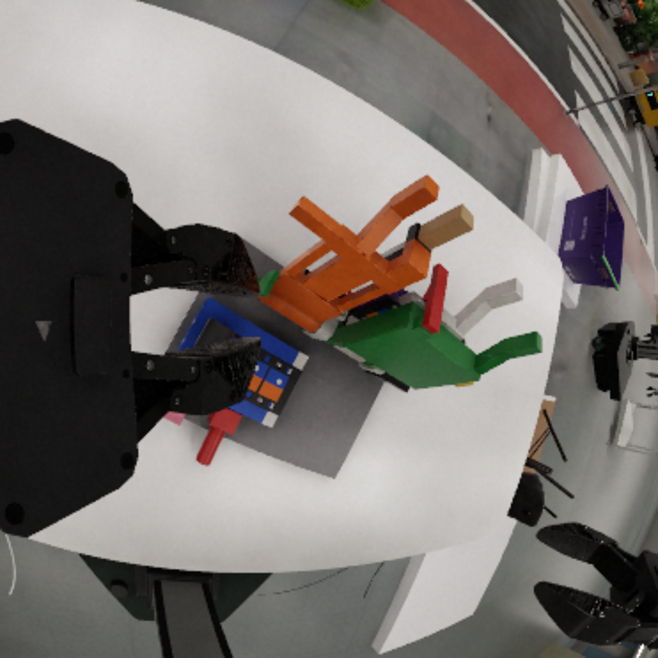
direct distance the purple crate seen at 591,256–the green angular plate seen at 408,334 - 1906 millimeters
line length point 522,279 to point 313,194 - 401 millimeters
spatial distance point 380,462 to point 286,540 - 154 millimeters
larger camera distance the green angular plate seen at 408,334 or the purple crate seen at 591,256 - the purple crate
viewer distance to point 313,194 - 346 millimeters
